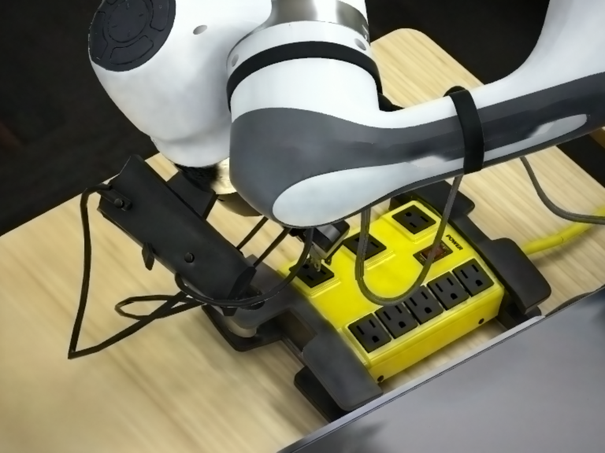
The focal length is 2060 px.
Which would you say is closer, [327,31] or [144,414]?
[327,31]

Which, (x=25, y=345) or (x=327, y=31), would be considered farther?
(x=25, y=345)

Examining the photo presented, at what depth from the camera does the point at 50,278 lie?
1.656m

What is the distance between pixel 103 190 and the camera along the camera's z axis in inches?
58.70

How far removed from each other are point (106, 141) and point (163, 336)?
1332 millimetres

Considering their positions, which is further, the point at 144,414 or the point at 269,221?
the point at 269,221

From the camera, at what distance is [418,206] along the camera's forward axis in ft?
5.683

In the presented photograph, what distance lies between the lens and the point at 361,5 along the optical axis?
1358mm

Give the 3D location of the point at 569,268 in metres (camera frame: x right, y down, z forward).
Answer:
(0.230, 0.036, 1.776)

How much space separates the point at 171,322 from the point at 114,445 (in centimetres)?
13.1

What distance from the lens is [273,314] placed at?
5.308 feet

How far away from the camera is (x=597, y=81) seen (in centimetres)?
129.5

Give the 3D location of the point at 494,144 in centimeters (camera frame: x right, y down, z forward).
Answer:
(12.2, -5.2, 130.7)

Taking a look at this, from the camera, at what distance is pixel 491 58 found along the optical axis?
3216 millimetres

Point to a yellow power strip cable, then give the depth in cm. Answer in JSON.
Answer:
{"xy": [561, 237], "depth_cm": 176.6}

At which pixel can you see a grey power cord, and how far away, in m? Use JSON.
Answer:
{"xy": [367, 218], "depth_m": 1.562}

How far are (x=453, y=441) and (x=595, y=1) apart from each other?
0.292 meters

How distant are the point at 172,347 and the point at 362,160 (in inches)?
15.65

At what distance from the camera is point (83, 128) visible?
9.681 ft
